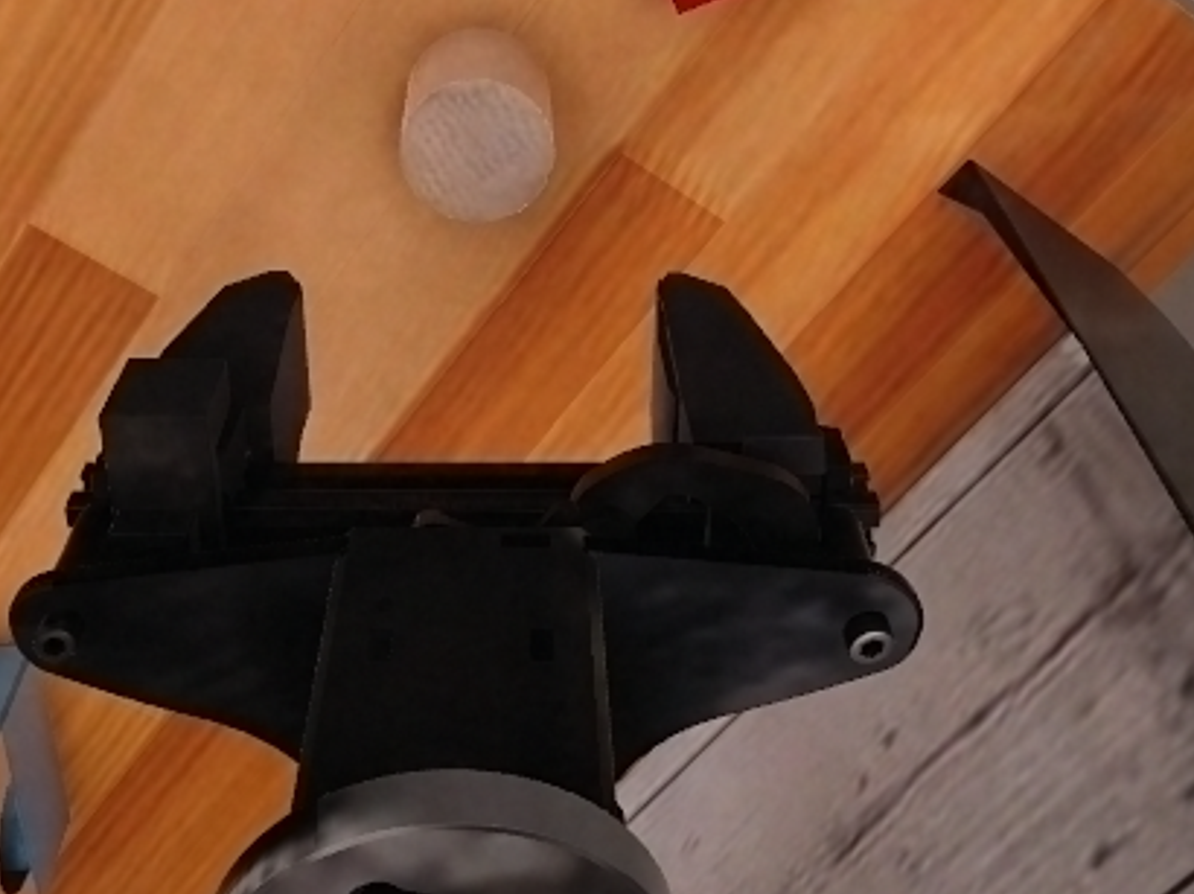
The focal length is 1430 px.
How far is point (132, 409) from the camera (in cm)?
16.8
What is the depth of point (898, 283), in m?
0.31
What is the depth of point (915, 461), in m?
0.33
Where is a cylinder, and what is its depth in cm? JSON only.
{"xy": [467, 147], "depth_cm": 26.3}
